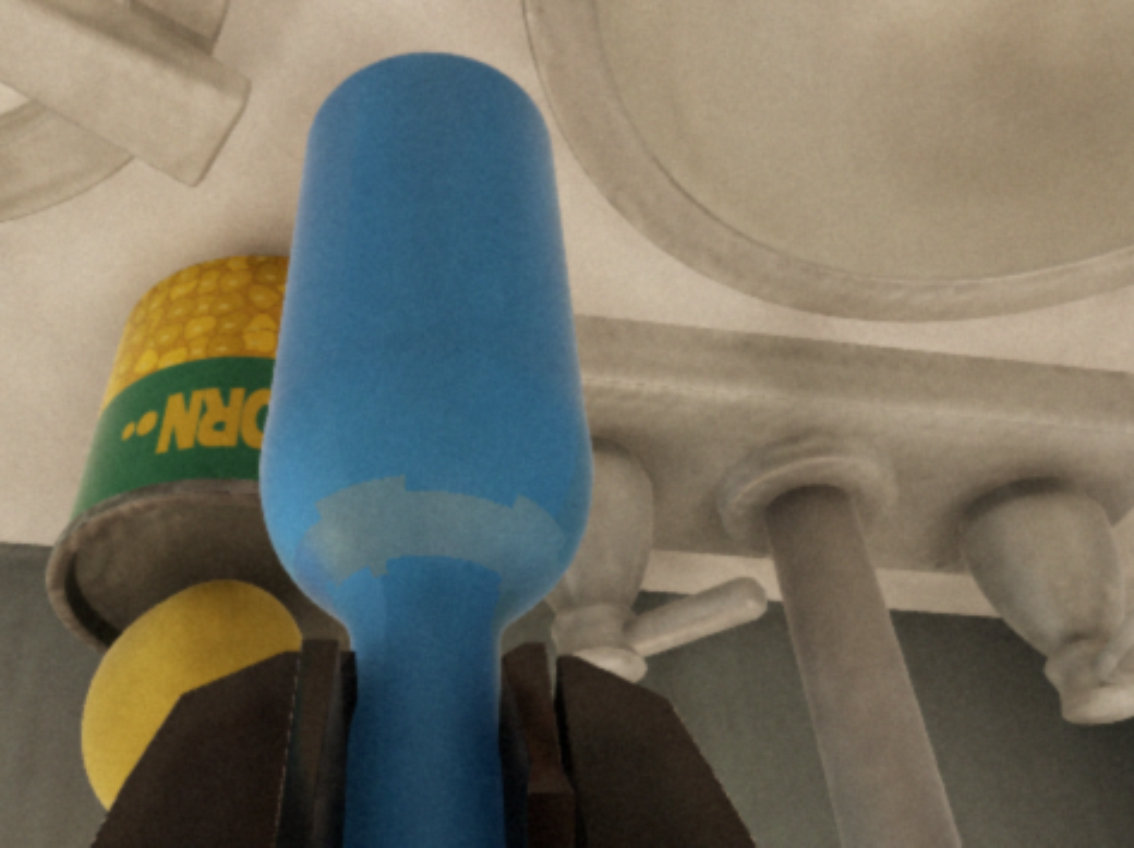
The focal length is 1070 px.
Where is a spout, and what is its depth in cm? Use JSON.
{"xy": [876, 777], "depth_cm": 17.7}
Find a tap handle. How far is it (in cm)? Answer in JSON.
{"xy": [1056, 600], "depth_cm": 21.1}
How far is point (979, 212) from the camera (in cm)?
21.0
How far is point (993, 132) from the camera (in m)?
0.214
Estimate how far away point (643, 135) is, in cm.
18.2
